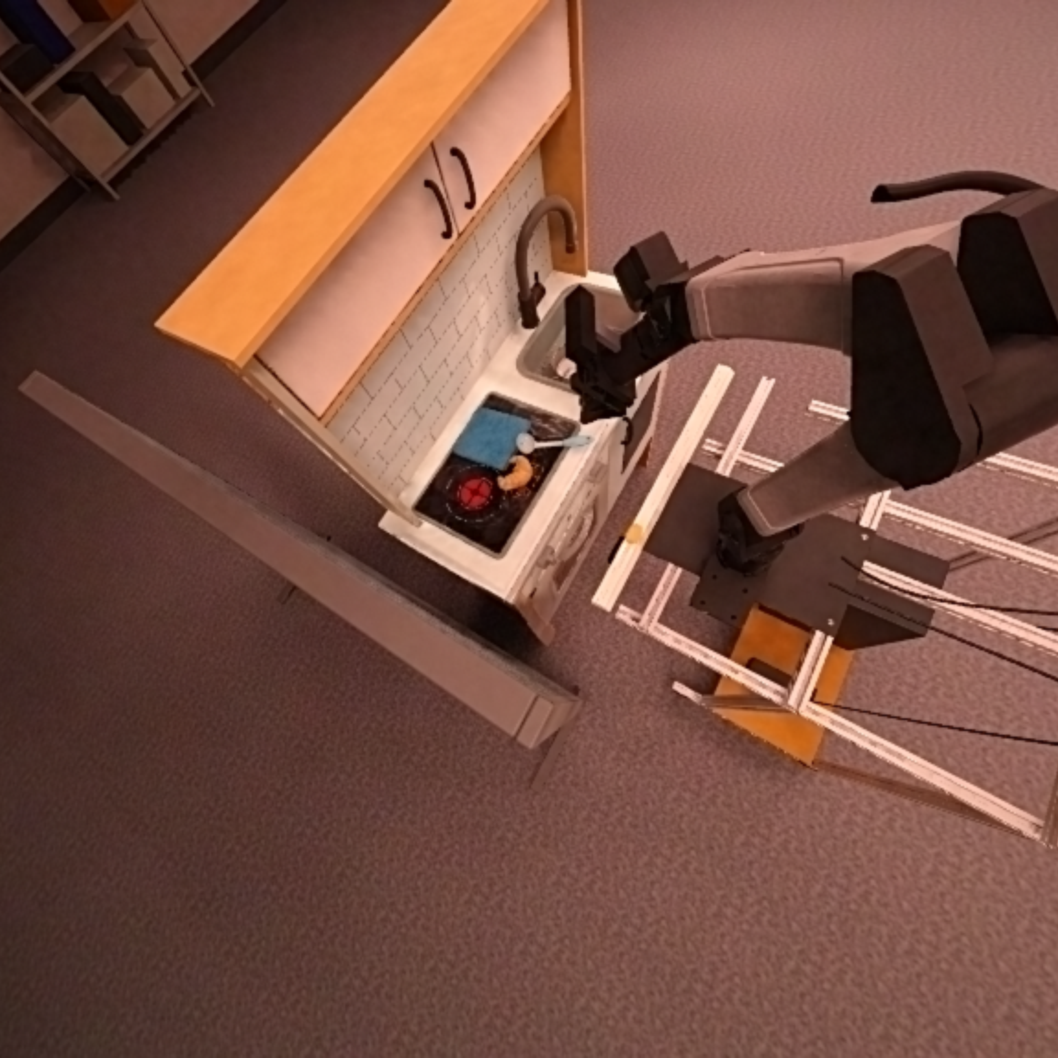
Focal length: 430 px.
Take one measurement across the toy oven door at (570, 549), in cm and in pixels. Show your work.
Physical span ~ 31.8 cm
Endpoints: (536, 613), (607, 485)
Span in pixels = sqrt((607 - 536)**2 + (613 - 485)**2) = 146 px
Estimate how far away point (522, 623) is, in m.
1.279
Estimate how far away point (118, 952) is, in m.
1.195
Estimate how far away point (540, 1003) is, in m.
0.963
